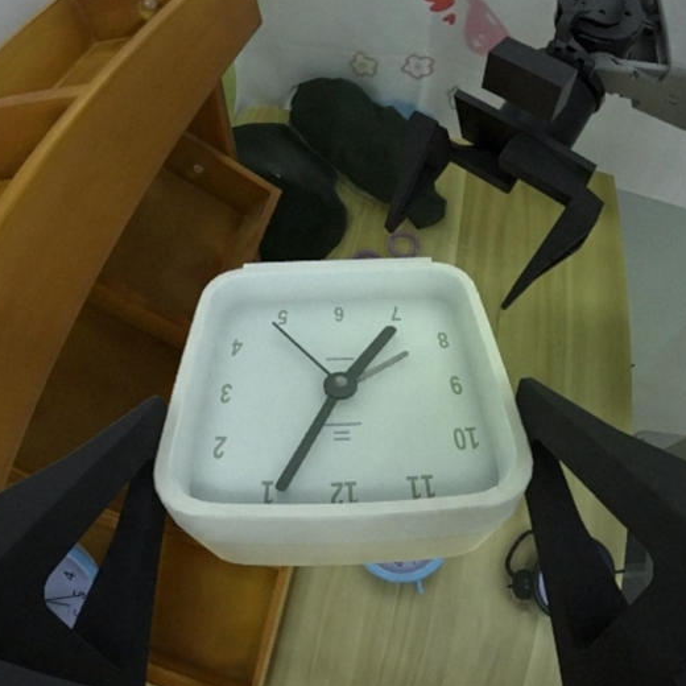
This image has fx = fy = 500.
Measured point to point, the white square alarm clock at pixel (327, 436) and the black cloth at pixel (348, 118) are 24in apart.
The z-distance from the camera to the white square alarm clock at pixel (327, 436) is 4in.
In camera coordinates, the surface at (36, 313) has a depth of 6in.
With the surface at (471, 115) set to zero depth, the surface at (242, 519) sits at -8in.
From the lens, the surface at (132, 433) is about 4in away.
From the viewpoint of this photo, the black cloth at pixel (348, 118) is 25in away.
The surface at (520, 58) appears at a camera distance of 8in.
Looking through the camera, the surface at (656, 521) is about 2in away.
